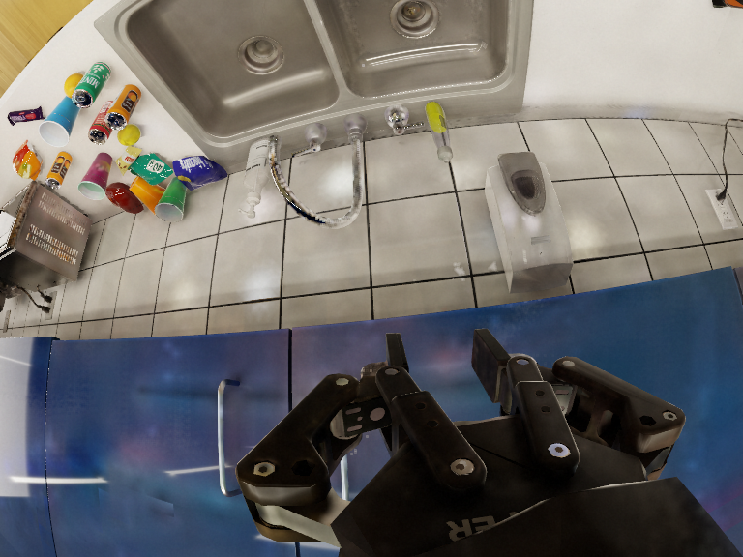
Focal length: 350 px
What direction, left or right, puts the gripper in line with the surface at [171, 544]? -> left
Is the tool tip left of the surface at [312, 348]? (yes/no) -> no
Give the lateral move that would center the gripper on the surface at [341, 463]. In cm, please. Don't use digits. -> left: five centimetres
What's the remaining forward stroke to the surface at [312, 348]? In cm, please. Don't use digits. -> eleven centimetres
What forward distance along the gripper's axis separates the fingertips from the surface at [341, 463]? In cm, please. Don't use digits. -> three centimetres
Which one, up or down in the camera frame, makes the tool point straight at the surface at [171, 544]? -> down
